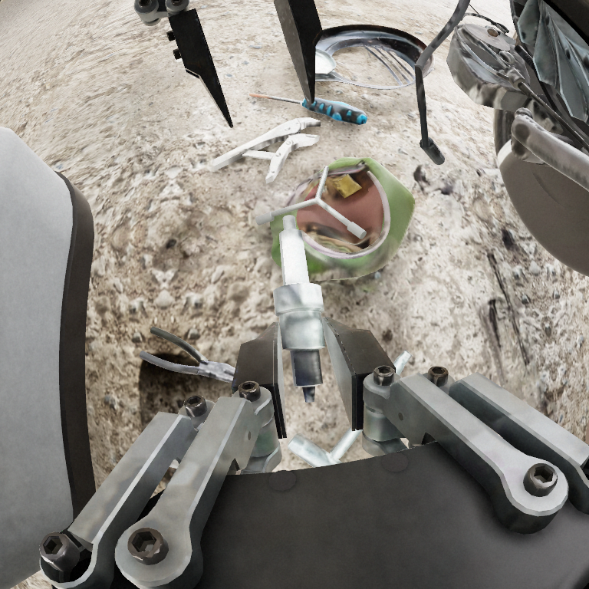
Query: Measure the sideways offset of the needle nose pliers at x=228, y=376 from the jaws.
Result: 6.9 centimeters left.
Query: How far is the fingertip position from the silver locking pliers at x=292, y=140?
Result: 36.9 centimeters.
Query: How far away along the pointing direction is the needle nose pliers at x=228, y=376 from the gripper fingertips?
Result: 16.9 centimeters.
Query: Looking through the wrist camera, do I go up or down to face the needle nose pliers at x=228, y=376 head-on?
Result: Down.
